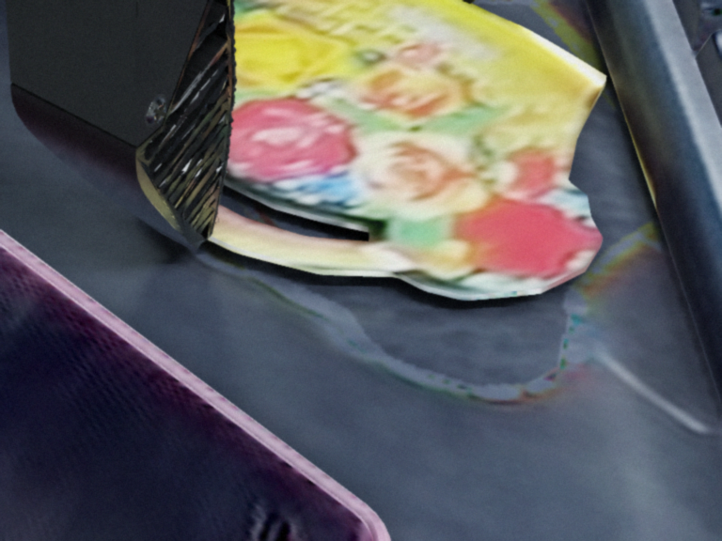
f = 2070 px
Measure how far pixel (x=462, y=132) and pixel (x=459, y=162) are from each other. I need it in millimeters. 9
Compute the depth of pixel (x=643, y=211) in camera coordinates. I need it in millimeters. 398
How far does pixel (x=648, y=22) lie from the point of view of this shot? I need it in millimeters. 416
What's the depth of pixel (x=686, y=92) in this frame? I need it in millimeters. 400
